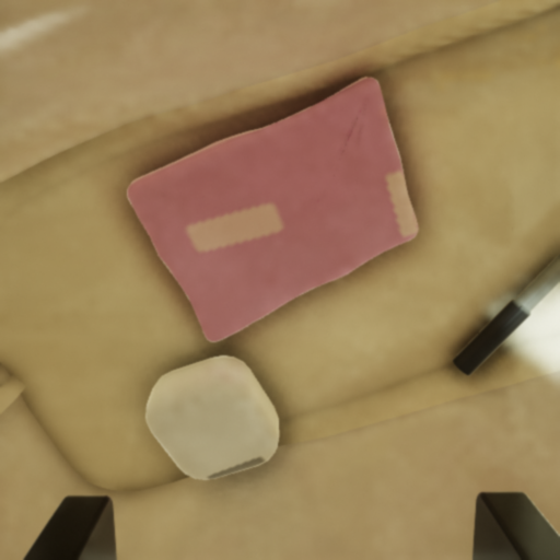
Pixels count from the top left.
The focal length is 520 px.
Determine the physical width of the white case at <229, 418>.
~4.1 centimeters

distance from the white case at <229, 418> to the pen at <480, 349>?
~9.0 centimeters

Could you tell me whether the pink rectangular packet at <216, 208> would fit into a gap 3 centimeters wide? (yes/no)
no

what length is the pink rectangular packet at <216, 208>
~7.8 centimeters

